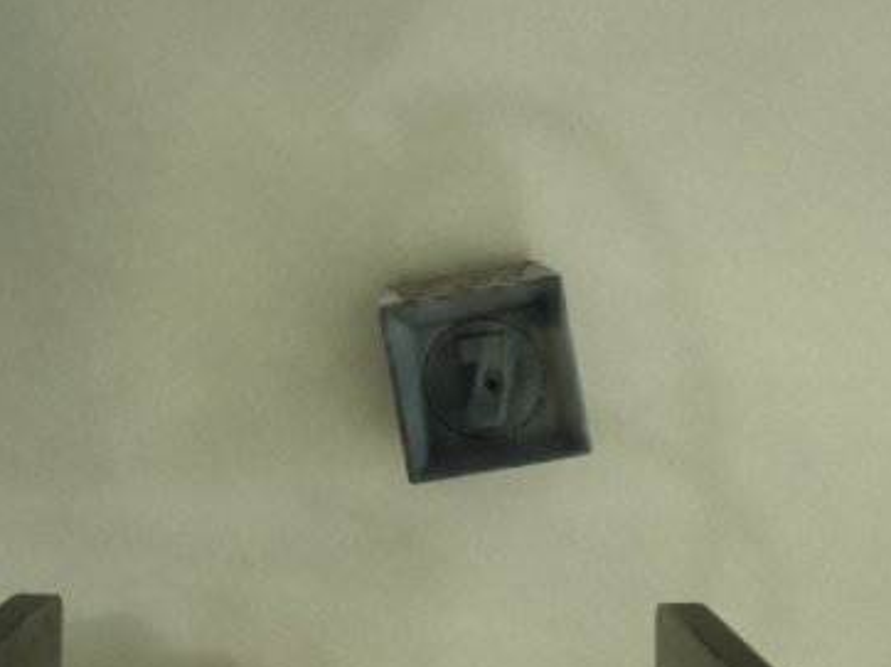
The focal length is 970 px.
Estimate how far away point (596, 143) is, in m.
0.34
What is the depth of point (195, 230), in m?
0.34
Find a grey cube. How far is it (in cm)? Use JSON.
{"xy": [481, 335], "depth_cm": 28.8}
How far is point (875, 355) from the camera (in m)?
0.34
